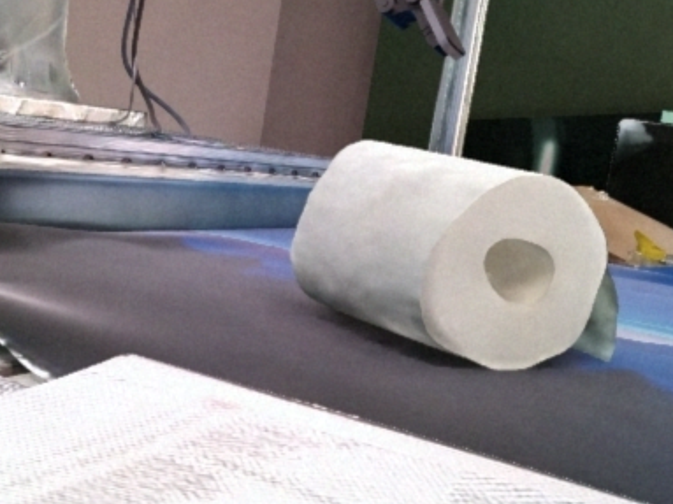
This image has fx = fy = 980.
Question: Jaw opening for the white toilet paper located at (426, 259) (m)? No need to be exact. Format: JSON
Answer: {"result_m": 0.09}

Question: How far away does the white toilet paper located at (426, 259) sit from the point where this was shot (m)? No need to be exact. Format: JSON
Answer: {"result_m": 0.42}

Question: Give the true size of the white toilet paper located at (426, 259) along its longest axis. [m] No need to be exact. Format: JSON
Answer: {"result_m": 0.17}

